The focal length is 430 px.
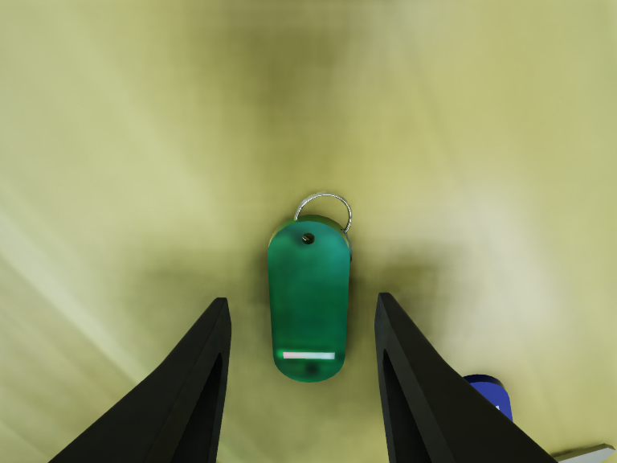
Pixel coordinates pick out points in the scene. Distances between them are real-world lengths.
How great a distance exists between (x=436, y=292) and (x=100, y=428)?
9.4 centimetres

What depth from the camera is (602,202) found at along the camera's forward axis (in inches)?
4.48

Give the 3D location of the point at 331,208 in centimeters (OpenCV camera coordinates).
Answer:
(0.6, -0.6, 11.6)

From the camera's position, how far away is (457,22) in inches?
3.69

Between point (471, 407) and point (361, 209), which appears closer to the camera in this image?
point (471, 407)

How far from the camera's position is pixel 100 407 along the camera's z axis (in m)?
0.156

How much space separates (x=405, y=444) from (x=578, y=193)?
7.8cm

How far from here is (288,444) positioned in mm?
165

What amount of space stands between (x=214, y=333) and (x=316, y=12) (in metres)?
0.078

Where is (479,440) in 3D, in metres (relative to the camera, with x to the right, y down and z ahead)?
(0.026, 0.032, 0.066)

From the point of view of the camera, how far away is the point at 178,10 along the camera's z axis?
0.306ft

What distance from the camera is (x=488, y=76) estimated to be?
0.325ft

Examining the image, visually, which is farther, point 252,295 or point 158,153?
point 252,295

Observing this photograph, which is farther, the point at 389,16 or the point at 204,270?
the point at 204,270

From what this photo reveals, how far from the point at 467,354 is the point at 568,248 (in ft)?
0.150

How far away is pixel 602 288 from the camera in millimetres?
127

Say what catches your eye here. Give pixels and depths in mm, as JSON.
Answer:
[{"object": "green key tag", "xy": [320, 299], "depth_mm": 123}]

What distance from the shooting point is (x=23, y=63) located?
3.90 inches
